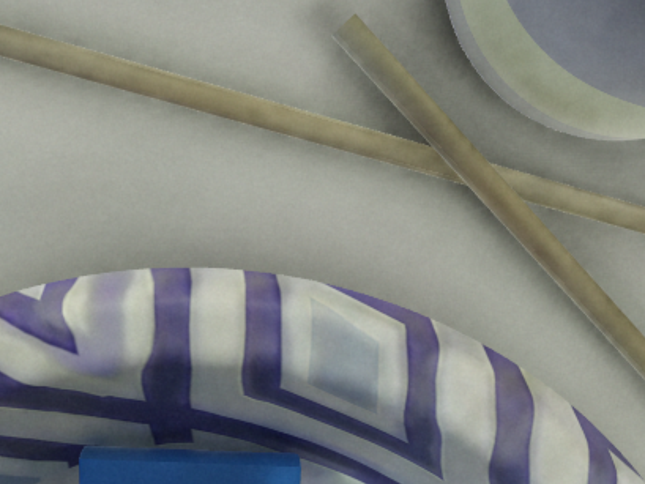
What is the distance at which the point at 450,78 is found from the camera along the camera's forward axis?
19.9 centimetres

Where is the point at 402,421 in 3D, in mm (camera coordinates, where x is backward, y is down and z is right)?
(-165, 23, 10)

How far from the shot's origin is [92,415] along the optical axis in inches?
6.71

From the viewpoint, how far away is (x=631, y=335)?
0.637 feet

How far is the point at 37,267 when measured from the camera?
0.642 feet

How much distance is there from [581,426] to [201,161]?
0.069 m

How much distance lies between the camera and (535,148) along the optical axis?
200 millimetres

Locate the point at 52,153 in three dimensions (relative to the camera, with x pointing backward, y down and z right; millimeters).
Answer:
(-195, -13, -40)

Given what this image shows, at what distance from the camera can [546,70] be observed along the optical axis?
16.3cm

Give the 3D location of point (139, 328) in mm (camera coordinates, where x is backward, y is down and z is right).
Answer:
(-158, 11, -22)

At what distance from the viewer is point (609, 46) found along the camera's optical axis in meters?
0.136

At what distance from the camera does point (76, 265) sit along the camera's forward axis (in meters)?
0.196

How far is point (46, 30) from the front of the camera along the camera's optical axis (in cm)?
19.5
